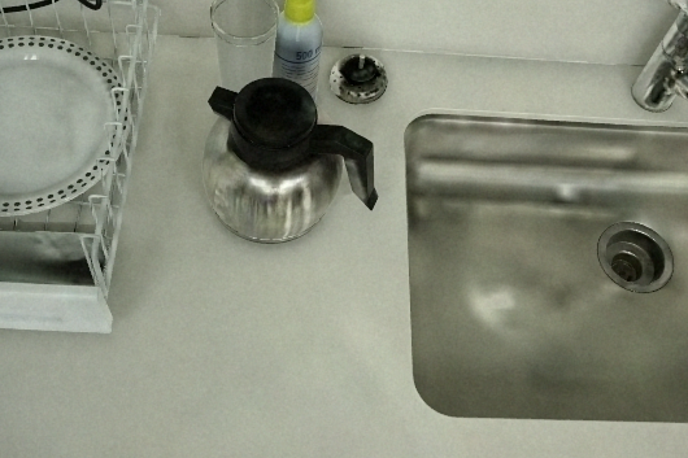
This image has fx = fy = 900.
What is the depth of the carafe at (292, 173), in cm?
103.8
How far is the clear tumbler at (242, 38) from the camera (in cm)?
106.0
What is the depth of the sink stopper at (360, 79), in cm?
123.2
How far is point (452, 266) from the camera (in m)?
1.263
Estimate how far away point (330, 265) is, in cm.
109.3
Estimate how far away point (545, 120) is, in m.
1.264
